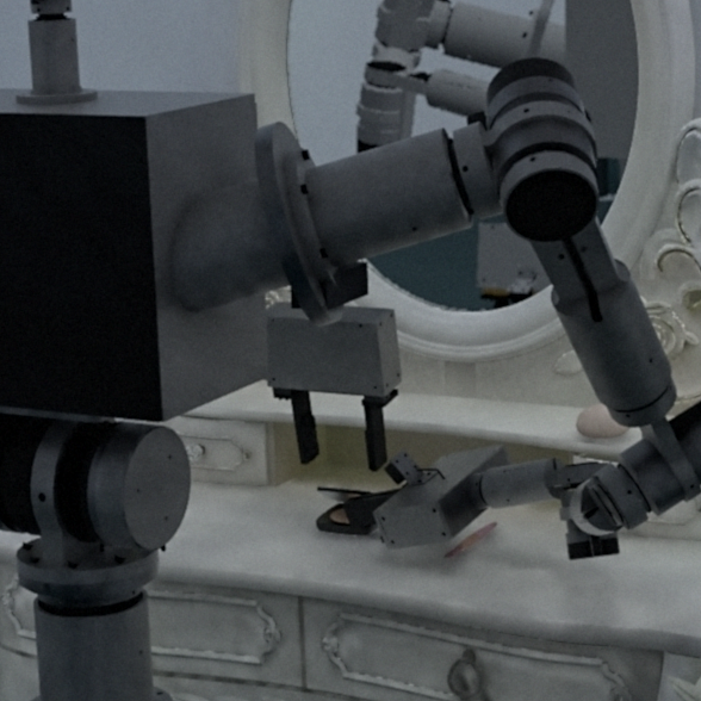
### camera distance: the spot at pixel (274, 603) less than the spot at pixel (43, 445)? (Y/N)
N

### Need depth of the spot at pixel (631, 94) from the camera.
2.38 m

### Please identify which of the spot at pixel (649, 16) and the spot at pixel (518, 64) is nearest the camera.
the spot at pixel (518, 64)

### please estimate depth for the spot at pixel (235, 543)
2.34 m

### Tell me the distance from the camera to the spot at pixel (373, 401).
2.29 m

